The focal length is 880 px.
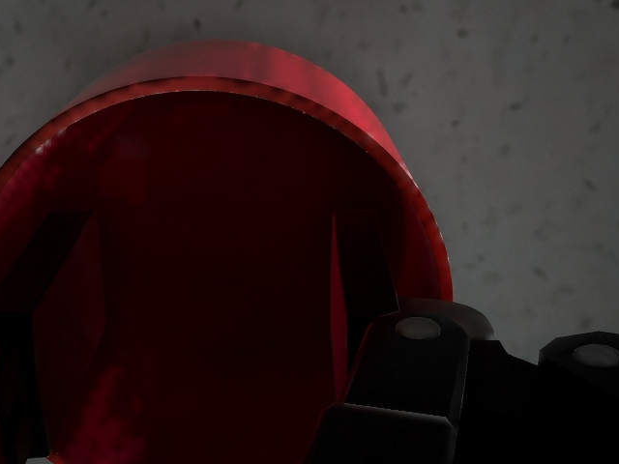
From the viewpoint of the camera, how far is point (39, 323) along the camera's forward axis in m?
0.110

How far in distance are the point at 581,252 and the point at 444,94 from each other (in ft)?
0.158

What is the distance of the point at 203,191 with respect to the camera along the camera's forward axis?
0.157 meters

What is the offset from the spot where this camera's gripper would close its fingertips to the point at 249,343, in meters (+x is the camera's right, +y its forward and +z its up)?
(0.004, 0.025, -0.016)

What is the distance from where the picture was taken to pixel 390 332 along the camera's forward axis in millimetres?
98

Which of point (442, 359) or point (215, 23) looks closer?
point (442, 359)

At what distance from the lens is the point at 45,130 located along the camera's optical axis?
0.117 meters

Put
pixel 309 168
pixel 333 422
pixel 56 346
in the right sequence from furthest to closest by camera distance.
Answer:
pixel 309 168
pixel 56 346
pixel 333 422

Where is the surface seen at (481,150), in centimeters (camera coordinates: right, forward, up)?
(3.5, 18.1, 1.7)

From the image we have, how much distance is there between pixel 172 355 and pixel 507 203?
7.6cm

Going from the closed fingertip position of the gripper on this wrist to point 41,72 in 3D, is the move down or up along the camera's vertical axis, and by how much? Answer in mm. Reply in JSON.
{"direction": "up", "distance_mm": 37}

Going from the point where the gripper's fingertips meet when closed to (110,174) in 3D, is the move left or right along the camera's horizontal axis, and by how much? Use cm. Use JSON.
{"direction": "left", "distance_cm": 2.0}

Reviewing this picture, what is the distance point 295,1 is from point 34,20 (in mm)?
50

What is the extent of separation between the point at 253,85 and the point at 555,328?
0.114m

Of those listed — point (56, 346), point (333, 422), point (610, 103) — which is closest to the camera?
point (333, 422)

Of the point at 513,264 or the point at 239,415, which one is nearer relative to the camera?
the point at 239,415

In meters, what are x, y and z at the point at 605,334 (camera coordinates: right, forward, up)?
(0.033, 0.098, -0.011)

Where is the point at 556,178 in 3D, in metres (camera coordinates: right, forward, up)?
(0.051, 0.184, 0.011)

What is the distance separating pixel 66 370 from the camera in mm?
123

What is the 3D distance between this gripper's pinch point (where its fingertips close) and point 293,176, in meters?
0.023

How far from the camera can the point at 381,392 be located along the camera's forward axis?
0.285 feet

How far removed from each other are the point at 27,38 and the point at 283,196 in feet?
0.197

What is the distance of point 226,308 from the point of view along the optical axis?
0.167 m

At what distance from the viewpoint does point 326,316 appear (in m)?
0.168

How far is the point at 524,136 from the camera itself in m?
0.180

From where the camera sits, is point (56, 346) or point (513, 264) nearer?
point (56, 346)
